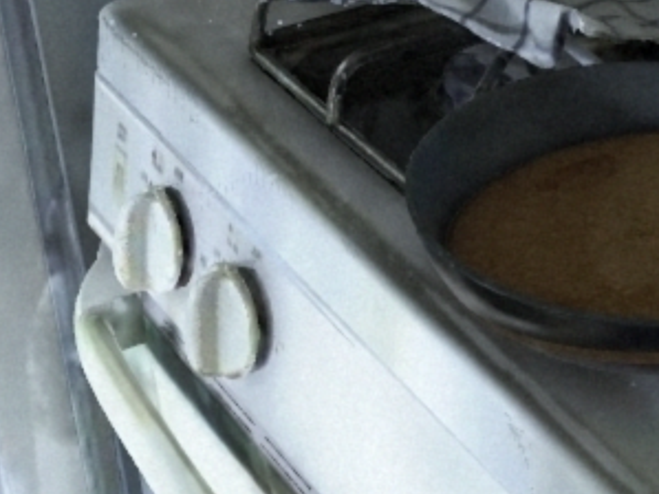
Question: What's the grasp width for the burner knob located at (221, 298)? Reply in plain English.
Answer: Something like 4.1 centimeters.

Question: Let me know the depth of the burner knob located at (221, 298). Reply in plain English.
Answer: 95.1 centimeters, roughly.

Question: Depth of the frying pan located at (616, 95) from the viewer? Reply in plain English.
Answer: It's about 92.0 centimeters away.

Question: Can you estimate how far the frying pan located at (616, 95) is from the burner knob located at (221, 298)? Reply in plain English.
Answer: That's roughly 20.4 centimeters.

